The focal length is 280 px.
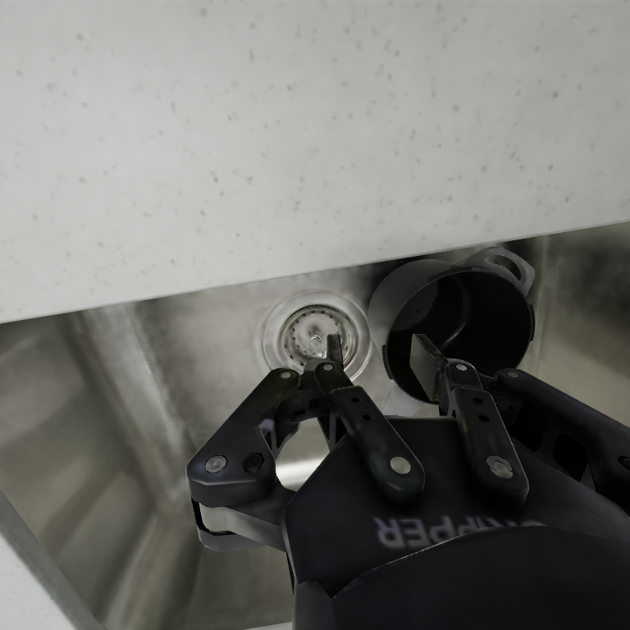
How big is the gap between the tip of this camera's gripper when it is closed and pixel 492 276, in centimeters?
11.6

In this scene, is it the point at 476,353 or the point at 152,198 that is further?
the point at 476,353

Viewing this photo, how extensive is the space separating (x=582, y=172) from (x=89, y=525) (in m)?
0.370

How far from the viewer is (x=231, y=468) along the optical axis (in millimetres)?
74

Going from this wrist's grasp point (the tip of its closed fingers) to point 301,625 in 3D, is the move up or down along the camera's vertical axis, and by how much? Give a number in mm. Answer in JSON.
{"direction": "down", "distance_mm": 34}

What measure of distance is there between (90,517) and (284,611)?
0.564 feet

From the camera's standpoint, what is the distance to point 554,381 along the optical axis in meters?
0.244

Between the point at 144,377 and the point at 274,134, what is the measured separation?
0.275 metres

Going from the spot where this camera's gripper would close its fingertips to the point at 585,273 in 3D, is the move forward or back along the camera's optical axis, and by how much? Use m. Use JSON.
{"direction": "forward", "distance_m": 0.031}

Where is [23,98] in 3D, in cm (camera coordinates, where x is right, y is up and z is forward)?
(-9.5, 7.0, 9.1)

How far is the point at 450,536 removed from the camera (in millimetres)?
60

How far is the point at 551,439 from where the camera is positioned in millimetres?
99

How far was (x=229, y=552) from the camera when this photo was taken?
10.86 inches

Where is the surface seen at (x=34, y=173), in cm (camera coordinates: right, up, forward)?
(-9.8, 5.0, 9.8)

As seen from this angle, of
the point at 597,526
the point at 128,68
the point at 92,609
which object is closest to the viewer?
the point at 597,526

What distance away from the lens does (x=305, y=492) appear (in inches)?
2.77

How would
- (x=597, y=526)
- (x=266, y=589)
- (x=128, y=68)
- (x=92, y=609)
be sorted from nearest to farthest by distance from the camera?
(x=597, y=526)
(x=128, y=68)
(x=92, y=609)
(x=266, y=589)

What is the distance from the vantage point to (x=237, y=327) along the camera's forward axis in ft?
0.921

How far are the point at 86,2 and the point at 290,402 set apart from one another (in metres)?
0.146

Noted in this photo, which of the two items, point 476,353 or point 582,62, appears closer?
point 582,62

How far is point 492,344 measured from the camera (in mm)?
250

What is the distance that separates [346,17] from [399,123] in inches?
1.38

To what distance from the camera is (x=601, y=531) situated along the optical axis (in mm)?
61

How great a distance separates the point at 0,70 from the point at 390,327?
0.212m

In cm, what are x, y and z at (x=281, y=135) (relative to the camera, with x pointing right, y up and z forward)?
(-1.2, 6.3, 9.9)

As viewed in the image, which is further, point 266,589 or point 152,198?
point 266,589

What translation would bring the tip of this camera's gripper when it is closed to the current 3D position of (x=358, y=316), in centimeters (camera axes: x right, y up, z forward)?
(0.8, 1.8, 11.6)
